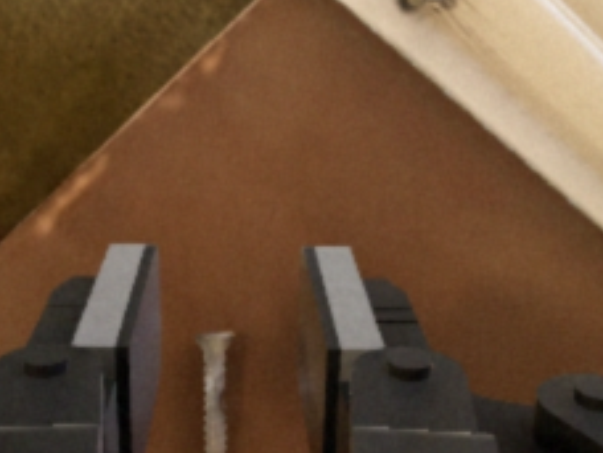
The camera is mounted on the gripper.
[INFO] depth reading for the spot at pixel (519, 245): 7.7in
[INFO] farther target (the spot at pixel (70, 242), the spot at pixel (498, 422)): The spot at pixel (70, 242)
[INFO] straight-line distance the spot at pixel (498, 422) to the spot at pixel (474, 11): 3.9in
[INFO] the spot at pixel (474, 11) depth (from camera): 7.7in
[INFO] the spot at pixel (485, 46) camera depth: 7.8in
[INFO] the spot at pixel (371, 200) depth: 7.7in
